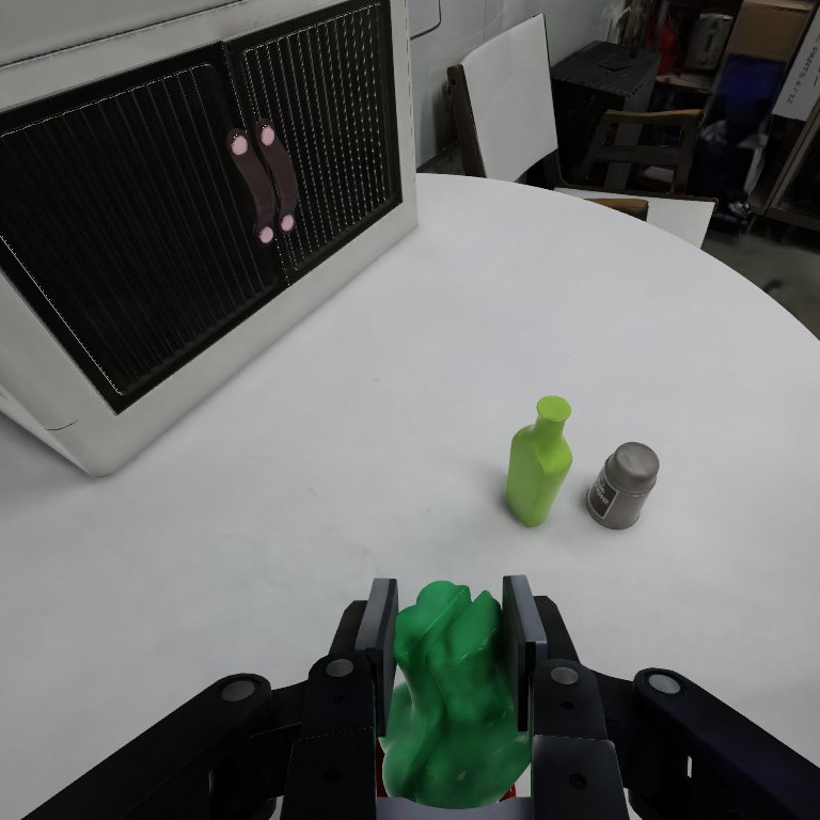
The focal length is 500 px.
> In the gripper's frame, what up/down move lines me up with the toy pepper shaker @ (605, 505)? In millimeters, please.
Down by 46 mm
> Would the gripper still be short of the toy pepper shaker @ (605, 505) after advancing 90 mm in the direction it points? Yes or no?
Yes
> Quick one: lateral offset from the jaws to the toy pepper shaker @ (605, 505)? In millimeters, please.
Right by 114 mm
